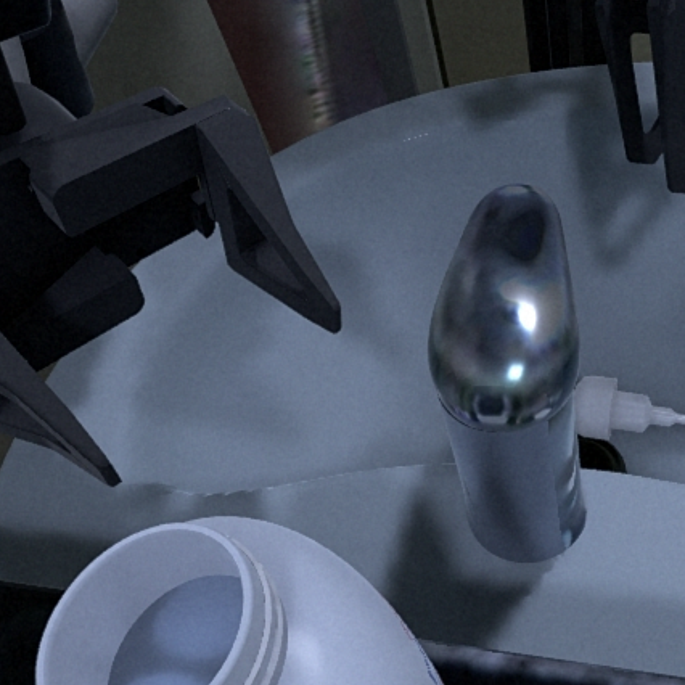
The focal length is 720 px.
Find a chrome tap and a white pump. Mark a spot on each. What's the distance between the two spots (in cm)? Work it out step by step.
Chrome tap: at (510, 496), depth ≈ 25.7 cm
White pump: at (595, 397), depth ≈ 46.8 cm
Difference across the image ≈ 8.2 cm
Depth difference = 46.8 − 25.7 = 21.1 cm
Total distance = √(difference across the image² + depth difference²) = √(8.2² + 21.1²) = 22.6 cm
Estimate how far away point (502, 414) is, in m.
0.217
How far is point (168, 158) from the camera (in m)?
0.241
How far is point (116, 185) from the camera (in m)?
0.233
